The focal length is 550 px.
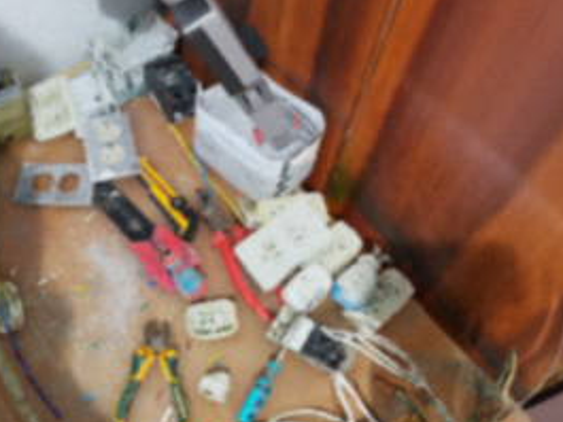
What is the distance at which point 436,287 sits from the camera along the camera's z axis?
0.724 m

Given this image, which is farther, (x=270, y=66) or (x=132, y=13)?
(x=132, y=13)

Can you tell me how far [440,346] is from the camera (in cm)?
67.3

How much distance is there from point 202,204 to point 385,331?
29.0 centimetres

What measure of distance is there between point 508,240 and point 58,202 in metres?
0.575

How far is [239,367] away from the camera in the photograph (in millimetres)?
626

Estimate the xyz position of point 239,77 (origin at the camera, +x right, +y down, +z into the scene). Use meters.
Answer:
(-0.044, -0.141, 0.563)

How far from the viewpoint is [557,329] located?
564mm

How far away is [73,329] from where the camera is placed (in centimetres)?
61.7

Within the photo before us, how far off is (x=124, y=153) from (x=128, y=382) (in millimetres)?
324

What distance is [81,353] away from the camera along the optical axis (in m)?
0.603

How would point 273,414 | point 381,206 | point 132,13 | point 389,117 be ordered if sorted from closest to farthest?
point 273,414 → point 389,117 → point 381,206 → point 132,13

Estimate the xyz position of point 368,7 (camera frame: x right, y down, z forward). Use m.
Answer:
(0.102, -0.232, 0.590)

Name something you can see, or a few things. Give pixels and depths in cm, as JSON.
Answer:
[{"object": "green orange cutters", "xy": [130, 391], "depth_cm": 56.9}, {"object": "red-handled wire stripper", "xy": [122, 215], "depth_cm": 70.3}, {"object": "cream electrical fixture", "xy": [49, 109], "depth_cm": 76.1}, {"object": "white outlet plate", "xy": [287, 227], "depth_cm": 69.3}, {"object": "black circuit breaker", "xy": [181, 88], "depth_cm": 76.9}]

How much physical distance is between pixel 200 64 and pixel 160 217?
35.5cm

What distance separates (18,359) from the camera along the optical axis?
0.584m

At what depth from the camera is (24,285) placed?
635 mm
